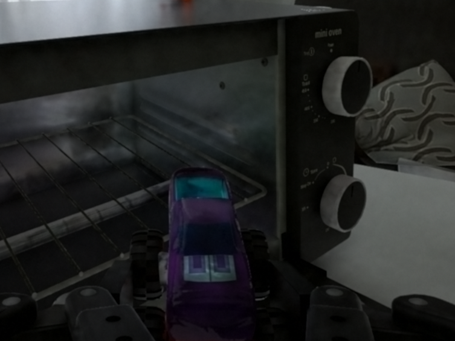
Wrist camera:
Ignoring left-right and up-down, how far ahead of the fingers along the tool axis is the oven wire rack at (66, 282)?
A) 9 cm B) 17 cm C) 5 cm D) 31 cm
C)

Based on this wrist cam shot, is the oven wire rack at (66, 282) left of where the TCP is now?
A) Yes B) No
A)

